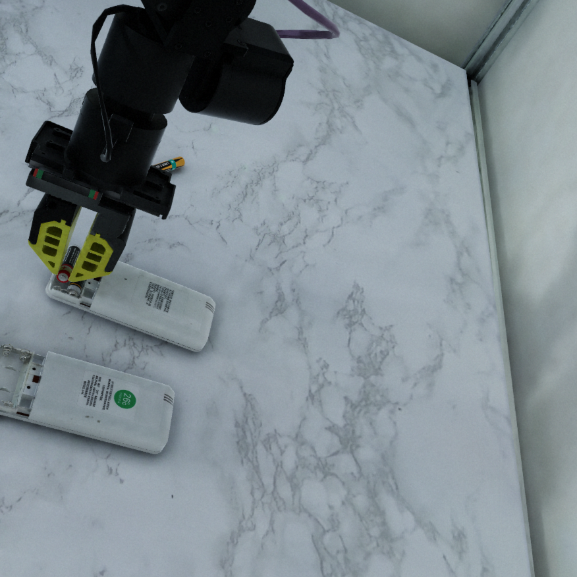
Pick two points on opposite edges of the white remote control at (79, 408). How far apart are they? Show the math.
True size ≈ 5.3 cm
Edge pixels: (73, 433), (91, 363)
Apparent size = √((91 − 73)² + (433 − 363)²) = 72 px
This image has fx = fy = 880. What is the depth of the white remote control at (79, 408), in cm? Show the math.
Distance from the camera = focal length × true size / apparent size = 880 × 5.3 / 72 = 64.8 cm
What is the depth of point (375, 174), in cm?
101.2
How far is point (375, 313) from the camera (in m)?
0.850
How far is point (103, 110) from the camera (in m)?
0.544
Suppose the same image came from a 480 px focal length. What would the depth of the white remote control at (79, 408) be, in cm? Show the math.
Distance from the camera = focal length × true size / apparent size = 480 × 5.3 / 72 = 35.3 cm
